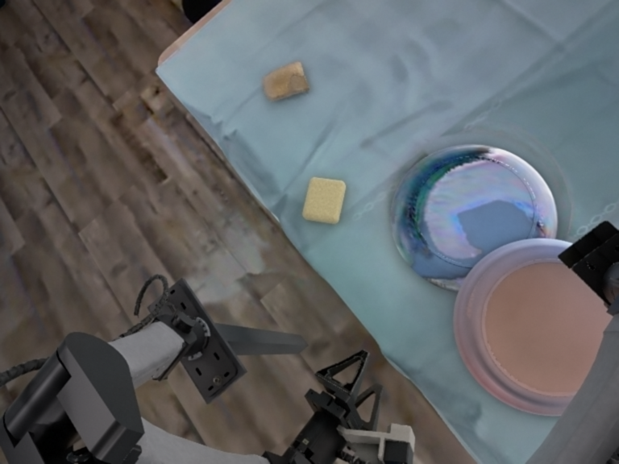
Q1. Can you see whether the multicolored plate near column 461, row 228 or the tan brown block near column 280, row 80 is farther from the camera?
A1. The tan brown block, I'd say.

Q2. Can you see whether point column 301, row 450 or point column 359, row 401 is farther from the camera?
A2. Point column 359, row 401, I'd say.

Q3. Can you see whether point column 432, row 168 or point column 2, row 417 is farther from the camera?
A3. Point column 432, row 168, I'd say.

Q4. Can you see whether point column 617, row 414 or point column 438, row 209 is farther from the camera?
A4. Point column 438, row 209, I'd say.

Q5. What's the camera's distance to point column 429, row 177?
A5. Around 0.70m.

